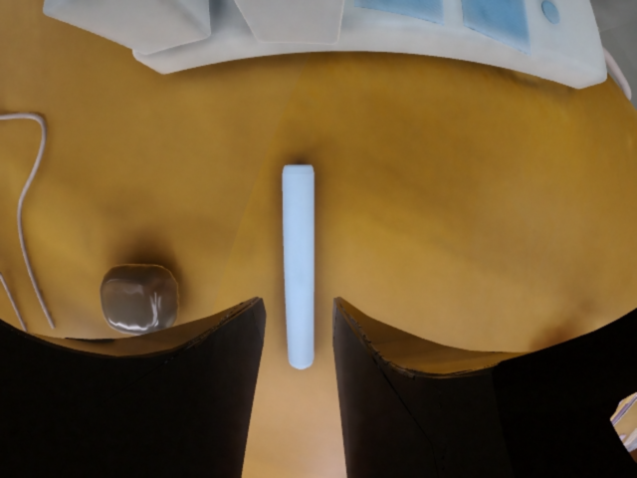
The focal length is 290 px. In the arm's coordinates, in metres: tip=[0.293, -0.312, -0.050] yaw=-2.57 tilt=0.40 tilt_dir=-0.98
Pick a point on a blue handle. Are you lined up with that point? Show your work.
Blue handle: at (301, 231)
Spot straight below the gripper: (300, 271)
Error right in the picture ≈ 0.001 m
Error up in the picture ≈ 0.017 m
Picture right, in the arm's axes = (cos(yaw), sin(yaw)) = (cos(-2.57), sin(-2.57)) = (-0.841, -0.541)
Picture up, in the arm's axes = (-sin(yaw), cos(yaw)) = (0.541, -0.841)
Move = error right · picture right + error up · picture up = 0.001 · (-0.841, -0.541) + 0.017 · (0.541, -0.841) = (0.008, -0.015) m
Target = tip + move = (0.293, -0.312) + (0.008, -0.015) = (0.301, -0.327) m
Distance to move = √(0.008² + (-0.015)²) = 0.017 m
Lined up (within 0.02 m)? 0.017 < 0.02, so yes
